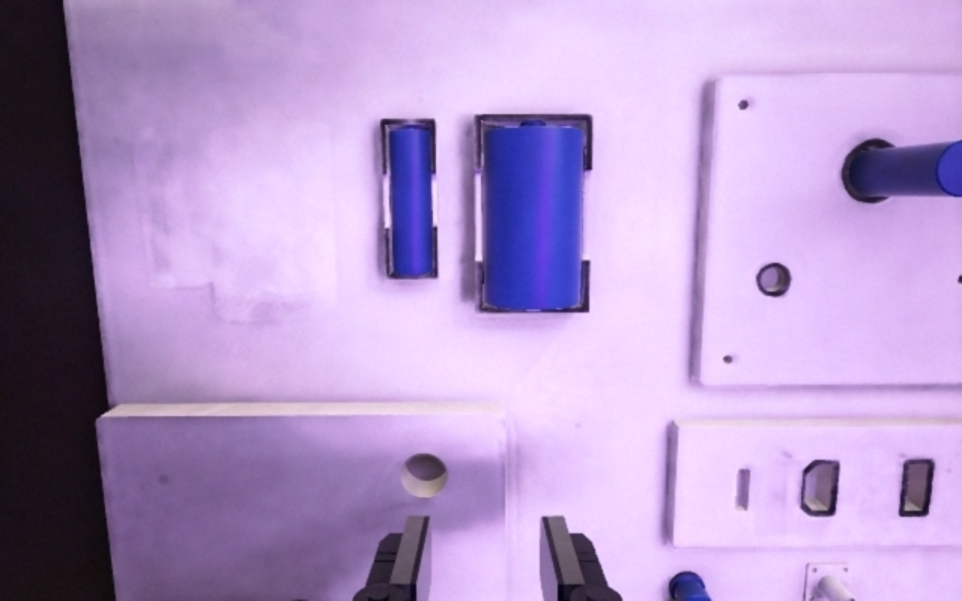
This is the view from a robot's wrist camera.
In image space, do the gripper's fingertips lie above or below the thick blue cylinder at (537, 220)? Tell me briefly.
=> The gripper's fingertips appear below the thick blue cylinder at (537, 220) in the frame.
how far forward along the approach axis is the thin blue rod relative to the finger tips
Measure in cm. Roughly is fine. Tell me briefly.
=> That'd be 5 centimetres.
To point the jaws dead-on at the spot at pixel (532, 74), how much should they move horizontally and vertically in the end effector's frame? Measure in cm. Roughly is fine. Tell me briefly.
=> Move 2 centimetres to the right and 15 centimetres up.
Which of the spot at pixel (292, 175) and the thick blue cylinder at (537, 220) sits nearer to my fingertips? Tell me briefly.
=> Looks like the thick blue cylinder at (537, 220).
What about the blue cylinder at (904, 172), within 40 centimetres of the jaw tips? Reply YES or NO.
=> YES.
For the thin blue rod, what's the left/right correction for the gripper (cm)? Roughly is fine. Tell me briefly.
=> Should be 3 centimetres to the left.
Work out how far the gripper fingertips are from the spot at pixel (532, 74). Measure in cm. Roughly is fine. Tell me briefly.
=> My estimate: 16 centimetres.
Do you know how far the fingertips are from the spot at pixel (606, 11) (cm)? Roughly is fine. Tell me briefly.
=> approx 18 centimetres
